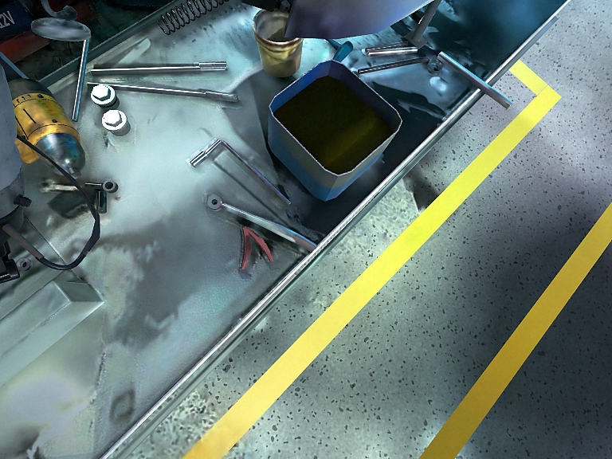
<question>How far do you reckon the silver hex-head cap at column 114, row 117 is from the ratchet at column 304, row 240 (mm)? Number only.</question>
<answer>379</answer>
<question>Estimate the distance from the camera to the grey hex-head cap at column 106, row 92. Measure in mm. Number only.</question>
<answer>540</answer>
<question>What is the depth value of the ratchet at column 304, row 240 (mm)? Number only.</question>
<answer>533</answer>
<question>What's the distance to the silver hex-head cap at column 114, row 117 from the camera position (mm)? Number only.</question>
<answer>531</answer>
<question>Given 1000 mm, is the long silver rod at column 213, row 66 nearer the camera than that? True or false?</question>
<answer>True.</answer>
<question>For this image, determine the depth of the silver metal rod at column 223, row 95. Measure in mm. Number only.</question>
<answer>587</answer>
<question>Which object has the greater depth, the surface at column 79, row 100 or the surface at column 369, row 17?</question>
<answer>surface at column 79, row 100</answer>
